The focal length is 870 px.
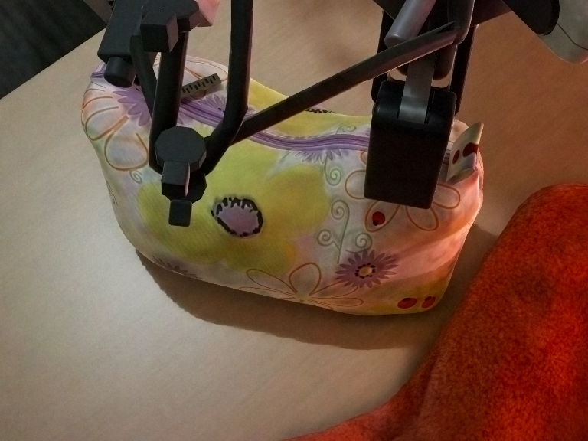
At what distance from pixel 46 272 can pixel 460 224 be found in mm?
275

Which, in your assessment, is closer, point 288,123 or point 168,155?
point 168,155

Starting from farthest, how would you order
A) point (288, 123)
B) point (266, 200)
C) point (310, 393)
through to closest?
point (310, 393) → point (288, 123) → point (266, 200)

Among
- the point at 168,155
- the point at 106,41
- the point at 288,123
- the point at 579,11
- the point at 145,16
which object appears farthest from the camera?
the point at 288,123

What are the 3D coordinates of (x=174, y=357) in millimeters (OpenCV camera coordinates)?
(-75, 86, 546)

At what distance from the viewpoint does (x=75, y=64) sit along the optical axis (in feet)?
2.07

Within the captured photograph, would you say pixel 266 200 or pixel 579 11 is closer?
pixel 579 11

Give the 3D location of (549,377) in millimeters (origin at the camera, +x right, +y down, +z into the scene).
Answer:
(139, 86, 476)

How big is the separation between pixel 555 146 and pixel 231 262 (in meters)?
0.24

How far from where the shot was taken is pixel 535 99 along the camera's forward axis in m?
0.60

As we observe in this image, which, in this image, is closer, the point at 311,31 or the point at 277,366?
the point at 277,366

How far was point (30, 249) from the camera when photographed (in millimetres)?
577

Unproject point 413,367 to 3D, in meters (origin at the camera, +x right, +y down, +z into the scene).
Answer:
(0.074, 0.091, 0.538)

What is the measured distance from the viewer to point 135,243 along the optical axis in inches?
20.49

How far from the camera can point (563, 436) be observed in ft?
1.55

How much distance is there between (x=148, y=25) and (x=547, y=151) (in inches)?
19.04

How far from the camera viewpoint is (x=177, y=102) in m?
0.19

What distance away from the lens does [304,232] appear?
47.6cm

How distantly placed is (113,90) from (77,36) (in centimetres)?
110.7

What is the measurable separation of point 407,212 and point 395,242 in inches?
0.86

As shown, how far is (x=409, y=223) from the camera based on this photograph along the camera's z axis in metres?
0.46

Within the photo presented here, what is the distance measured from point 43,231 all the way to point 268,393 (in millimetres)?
187

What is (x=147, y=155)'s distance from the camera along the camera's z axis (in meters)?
0.48
